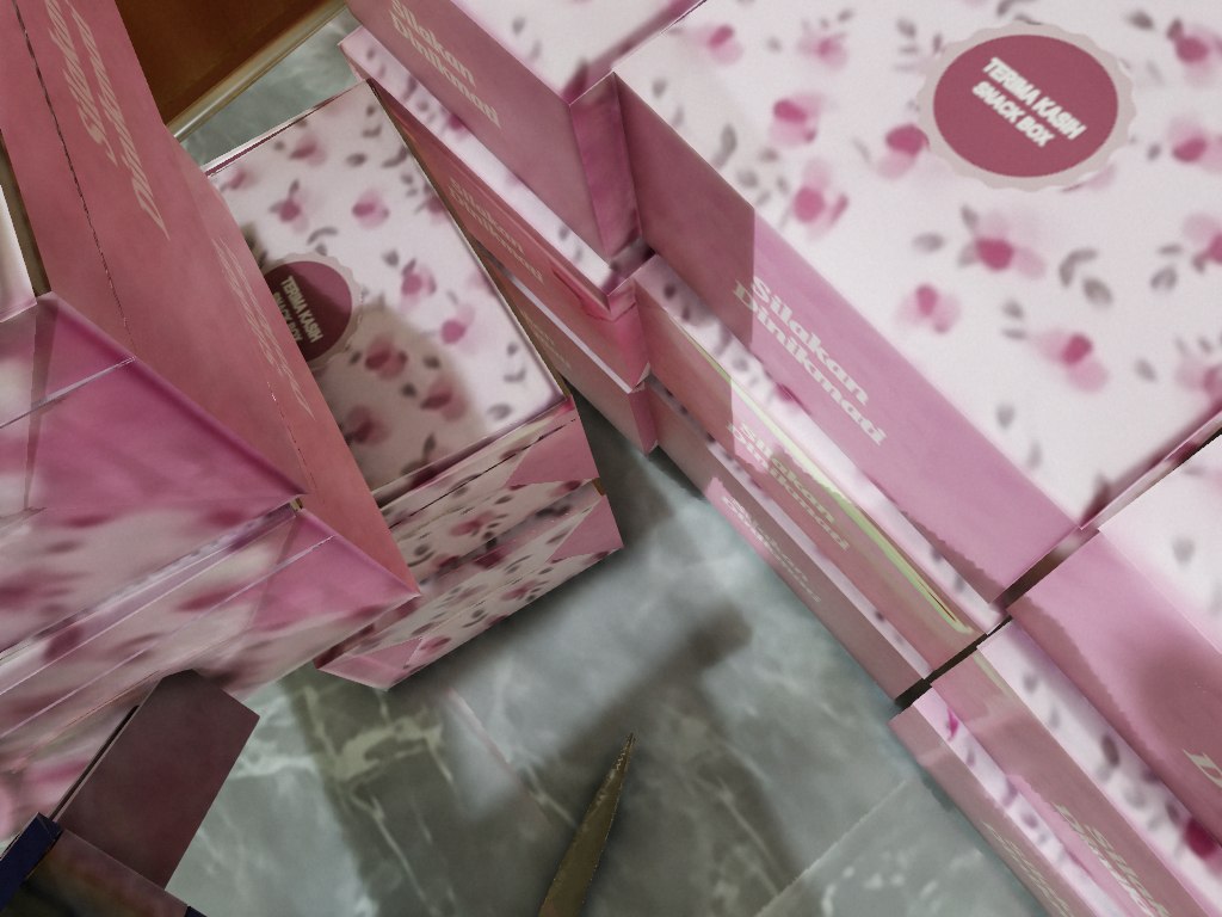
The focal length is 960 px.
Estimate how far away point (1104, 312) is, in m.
0.185
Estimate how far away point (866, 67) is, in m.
0.212
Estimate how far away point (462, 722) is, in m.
0.389
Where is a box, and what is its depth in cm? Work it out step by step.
Pixel: (470, 598)
Edges: (338, 675), (610, 510)
Size in pixels = √((610 - 338)² + (675 - 510)²) = 318 px
Physical size ≈ 11.6 cm
Distance = focal length · physical size / size in pixels = 960 · 11.6 / 318 = 35.0 cm
